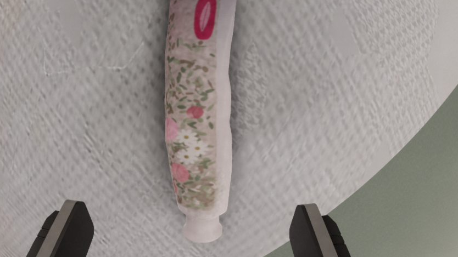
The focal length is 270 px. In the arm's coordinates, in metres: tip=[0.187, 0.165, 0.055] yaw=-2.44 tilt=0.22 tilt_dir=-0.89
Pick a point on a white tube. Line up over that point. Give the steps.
White tube: pixel (211, 148)
Going straight down, the gripper lands at: (195, 149)
Error right in the picture ≈ 0.011 m
Error up in the picture ≈ 0.000 m
Picture right, in the arm's axes = (cos(yaw), sin(yaw)) = (cos(-2.44), sin(-2.44)) = (-0.764, -0.645)
Picture up, in the arm's axes = (-sin(yaw), cos(yaw)) = (0.645, -0.764)
Move = error right × picture right + error up × picture up = 0.011 × (-0.764, -0.645) + 0.000 × (0.645, -0.764) = (-0.008, -0.007) m
Target = tip + move = (0.187, 0.165) + (-0.008, -0.007) = (0.179, 0.158) m
Distance to move = √((-0.008)² + (-0.007)²) = 0.011 m
Lined up already (within 0.02 m)? 0.011 < 0.02, so yes
